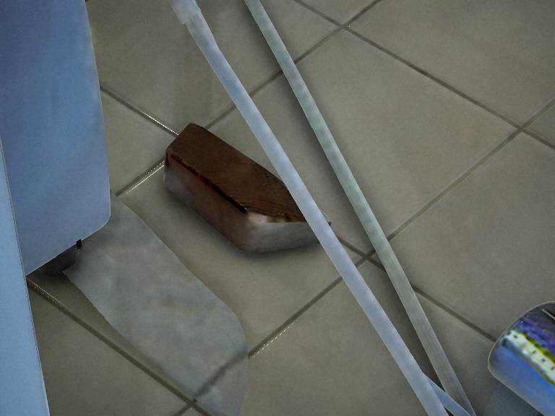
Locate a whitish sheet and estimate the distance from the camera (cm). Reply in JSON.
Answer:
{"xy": [120, 276], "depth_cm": 83.7}

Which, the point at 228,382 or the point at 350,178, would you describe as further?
the point at 350,178

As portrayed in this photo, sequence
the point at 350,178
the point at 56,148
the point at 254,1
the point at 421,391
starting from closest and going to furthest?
the point at 421,391, the point at 56,148, the point at 350,178, the point at 254,1

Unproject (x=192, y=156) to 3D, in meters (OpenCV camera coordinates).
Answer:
(-0.038, -0.023, 0.863)

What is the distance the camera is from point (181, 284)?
833 mm

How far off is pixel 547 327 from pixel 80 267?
20.9cm

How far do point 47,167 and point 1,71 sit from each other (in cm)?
6.1

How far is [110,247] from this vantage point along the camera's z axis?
0.849 meters

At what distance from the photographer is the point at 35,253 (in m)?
0.814

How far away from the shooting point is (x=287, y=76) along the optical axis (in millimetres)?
927

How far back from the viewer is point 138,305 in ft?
2.719

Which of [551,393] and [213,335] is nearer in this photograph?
[551,393]

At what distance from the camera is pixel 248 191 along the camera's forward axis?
2.786 feet

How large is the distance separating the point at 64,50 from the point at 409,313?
0.188 metres

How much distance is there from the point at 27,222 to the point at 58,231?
0.067ft

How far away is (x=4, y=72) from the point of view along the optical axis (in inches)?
29.24

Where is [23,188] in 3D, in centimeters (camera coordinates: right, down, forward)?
(-10.4, -0.8, 78.6)

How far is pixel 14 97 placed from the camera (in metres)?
0.754
